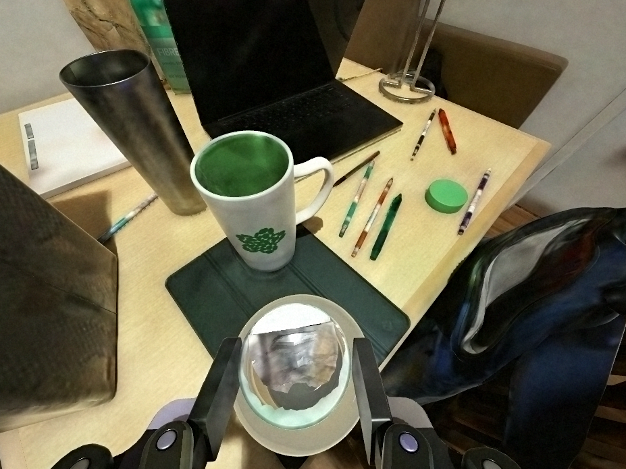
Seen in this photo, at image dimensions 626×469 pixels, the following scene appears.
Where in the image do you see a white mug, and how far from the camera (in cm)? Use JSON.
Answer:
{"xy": [237, 162], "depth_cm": 23.7}

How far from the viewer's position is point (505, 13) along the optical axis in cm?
93.3

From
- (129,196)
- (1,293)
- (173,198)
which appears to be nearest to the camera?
(1,293)

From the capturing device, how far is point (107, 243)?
336 millimetres

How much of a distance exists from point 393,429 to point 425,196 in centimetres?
38.8

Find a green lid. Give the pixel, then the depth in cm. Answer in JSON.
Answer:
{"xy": [443, 198], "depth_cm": 36.9}

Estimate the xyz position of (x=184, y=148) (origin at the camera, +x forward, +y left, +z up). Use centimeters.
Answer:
(29.2, 16.3, 10.8)

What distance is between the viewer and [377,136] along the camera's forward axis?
0.460 metres

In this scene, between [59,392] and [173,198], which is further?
[173,198]

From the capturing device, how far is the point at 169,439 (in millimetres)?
60

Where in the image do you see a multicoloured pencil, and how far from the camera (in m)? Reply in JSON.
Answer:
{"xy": [480, 191], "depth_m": 0.392}

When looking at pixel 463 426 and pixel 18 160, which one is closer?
pixel 18 160

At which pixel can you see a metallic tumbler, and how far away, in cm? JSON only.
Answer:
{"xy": [138, 95], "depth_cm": 22.2}

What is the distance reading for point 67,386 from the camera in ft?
0.612

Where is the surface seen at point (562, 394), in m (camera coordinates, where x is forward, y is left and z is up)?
(0.218, -0.234, -0.150)

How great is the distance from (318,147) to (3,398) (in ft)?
1.479

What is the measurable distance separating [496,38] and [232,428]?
58.69 inches

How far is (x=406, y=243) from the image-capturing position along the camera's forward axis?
34.5 cm

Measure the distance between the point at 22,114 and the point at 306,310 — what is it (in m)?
0.783

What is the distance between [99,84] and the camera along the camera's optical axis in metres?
0.250

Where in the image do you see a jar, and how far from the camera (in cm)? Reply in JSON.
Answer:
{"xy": [313, 416], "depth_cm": 8.7}

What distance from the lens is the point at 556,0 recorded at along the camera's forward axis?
2.742 ft
